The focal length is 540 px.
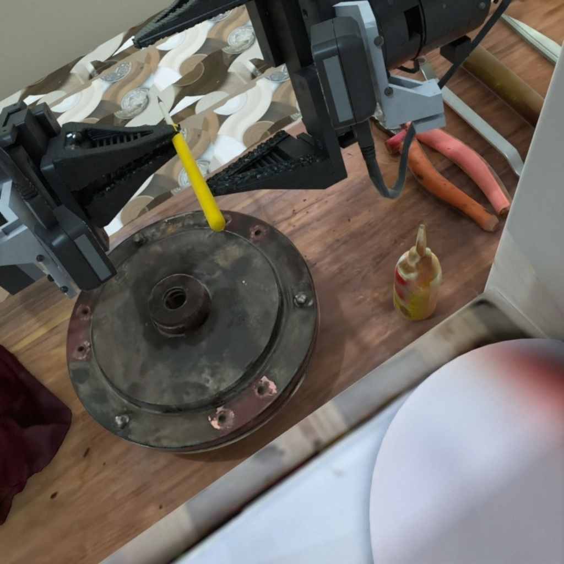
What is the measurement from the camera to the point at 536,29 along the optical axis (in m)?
0.618

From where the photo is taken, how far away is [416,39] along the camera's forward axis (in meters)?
0.321

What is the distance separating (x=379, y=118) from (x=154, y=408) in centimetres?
38.0

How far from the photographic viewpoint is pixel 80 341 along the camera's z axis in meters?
0.447

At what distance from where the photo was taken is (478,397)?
207mm

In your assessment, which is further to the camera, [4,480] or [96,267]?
[4,480]

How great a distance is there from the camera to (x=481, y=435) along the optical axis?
0.656ft

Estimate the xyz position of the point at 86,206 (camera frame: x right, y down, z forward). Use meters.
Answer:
(-0.126, -0.048, 0.344)

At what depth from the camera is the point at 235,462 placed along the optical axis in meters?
0.446

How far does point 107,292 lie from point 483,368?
33.0cm

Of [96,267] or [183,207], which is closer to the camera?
[96,267]

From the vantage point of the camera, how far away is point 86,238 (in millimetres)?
295

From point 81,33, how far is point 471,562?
1.795 m

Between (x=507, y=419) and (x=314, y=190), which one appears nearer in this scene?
(x=507, y=419)

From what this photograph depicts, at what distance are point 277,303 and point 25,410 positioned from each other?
0.262 meters

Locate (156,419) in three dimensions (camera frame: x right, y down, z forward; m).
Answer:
(-0.094, 0.103, 0.402)

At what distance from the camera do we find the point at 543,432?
0.196 meters
